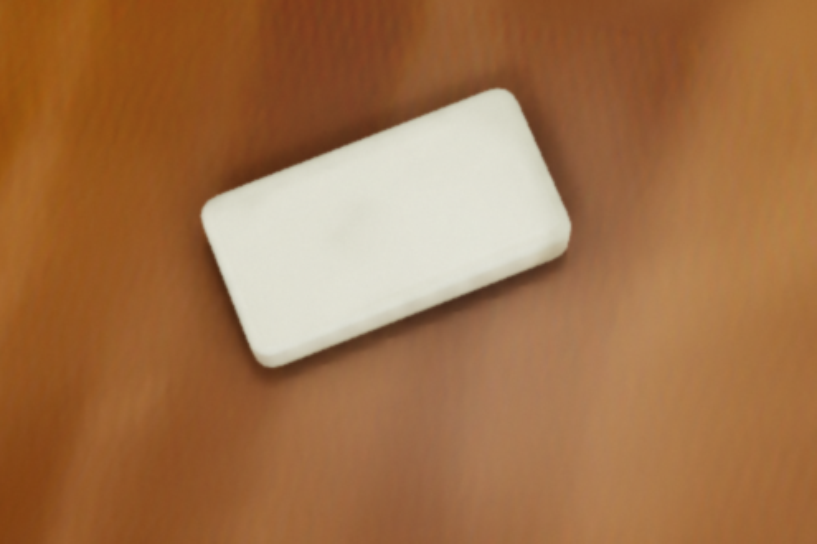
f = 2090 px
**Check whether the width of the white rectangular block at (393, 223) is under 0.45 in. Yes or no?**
no

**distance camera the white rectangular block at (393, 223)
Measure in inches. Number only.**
11.7

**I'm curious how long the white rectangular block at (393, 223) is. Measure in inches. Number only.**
1.9

